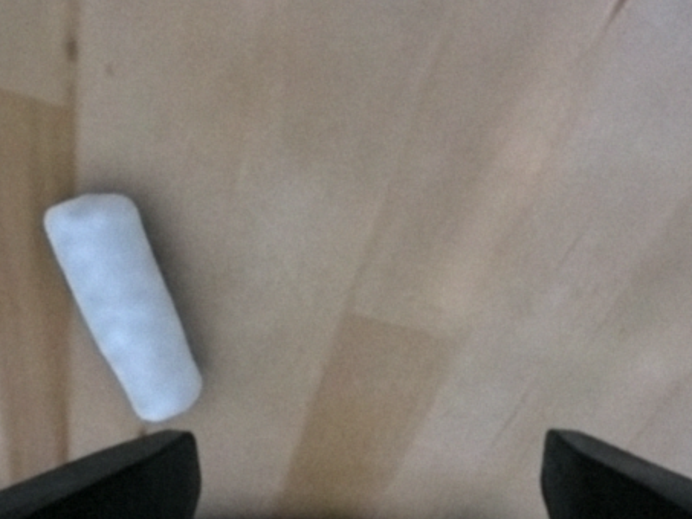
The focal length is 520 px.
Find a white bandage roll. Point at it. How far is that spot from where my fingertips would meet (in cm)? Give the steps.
Where the fingertips would meet: at (369, 446), depth ≈ 7.5 cm
White bandage roll: at (139, 298), depth ≈ 15.8 cm
Forward = object depth − fingertip depth = 15.8 − 7.5 = 8.3 cm
Right of the fingertips ≈ -6.9 cm
Down from the fingertips ≈ -2.5 cm
Straight-line distance = √(forward² + right² + down²) = √(8.3² + (-6.9)² + (-2.5)²) = 11.1 cm
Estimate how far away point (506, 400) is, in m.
0.218
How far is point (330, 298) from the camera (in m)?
0.188
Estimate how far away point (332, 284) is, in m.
0.185
